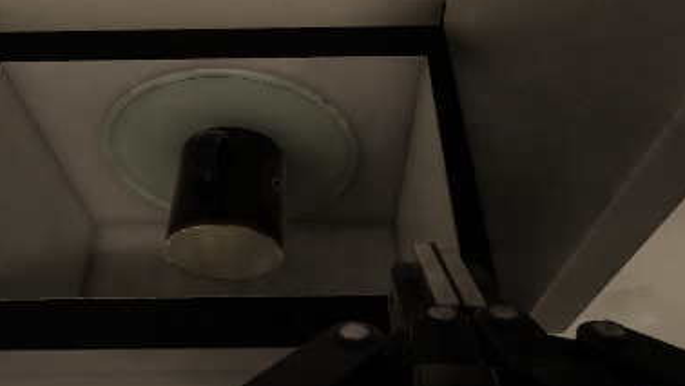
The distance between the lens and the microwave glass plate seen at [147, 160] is 512 millimetres.
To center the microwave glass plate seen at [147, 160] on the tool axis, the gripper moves 175 millimetres to the left and 56 millimetres down.
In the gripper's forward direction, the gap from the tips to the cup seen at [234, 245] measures 316 millimetres.
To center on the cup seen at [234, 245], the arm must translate left.
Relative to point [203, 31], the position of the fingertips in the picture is lower.
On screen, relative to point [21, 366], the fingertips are higher.
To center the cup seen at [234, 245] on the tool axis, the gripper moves 100 millimetres to the left and 123 millimetres down.
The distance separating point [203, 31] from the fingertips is 320 millimetres.
